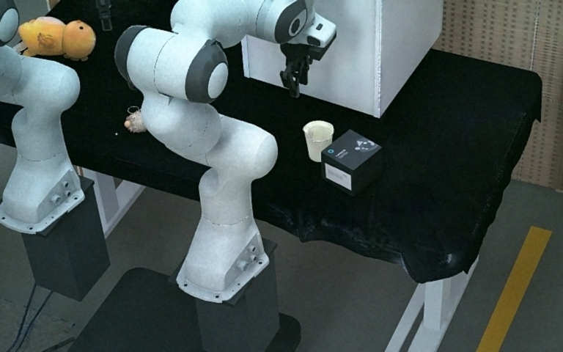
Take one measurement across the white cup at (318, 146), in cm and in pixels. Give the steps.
Physical span ≈ 10.0 cm
Endpoints: (318, 121), (318, 162)
Apparent span = 162 − 121 = 41 px
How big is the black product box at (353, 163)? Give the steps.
Physical span ≈ 14.5 cm
Endpoints: (326, 147), (376, 177)
Apparent span = √((376 − 326)² + (177 − 147)²) = 58 px
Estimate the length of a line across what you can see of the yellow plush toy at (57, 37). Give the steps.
Physical span ≈ 20.5 cm
Endpoints: (19, 34), (95, 41)
Apparent span = √((95 − 19)² + (41 − 34)²) = 76 px
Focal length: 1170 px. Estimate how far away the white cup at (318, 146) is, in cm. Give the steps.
Distance from the camera = focal length × physical span / apparent span = 1170 × 10.0 / 41 = 285.4 cm
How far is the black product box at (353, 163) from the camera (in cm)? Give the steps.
Distance from the camera = focal length × physical span / apparent span = 1170 × 14.5 / 58 = 292.5 cm
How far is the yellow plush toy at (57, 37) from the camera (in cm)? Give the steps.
Distance from the camera = focal length × physical span / apparent span = 1170 × 20.5 / 76 = 315.6 cm
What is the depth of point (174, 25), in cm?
215.4
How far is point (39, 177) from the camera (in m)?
2.722
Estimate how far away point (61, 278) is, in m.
2.960
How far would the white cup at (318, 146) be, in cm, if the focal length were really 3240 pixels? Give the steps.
Distance from the camera = focal length × physical span / apparent span = 3240 × 10.0 / 41 = 790.2 cm
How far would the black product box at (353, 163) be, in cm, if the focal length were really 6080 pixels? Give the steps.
Distance from the camera = focal length × physical span / apparent span = 6080 × 14.5 / 58 = 1520.0 cm
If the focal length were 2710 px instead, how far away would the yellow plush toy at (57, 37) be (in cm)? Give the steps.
Distance from the camera = focal length × physical span / apparent span = 2710 × 20.5 / 76 = 731.0 cm
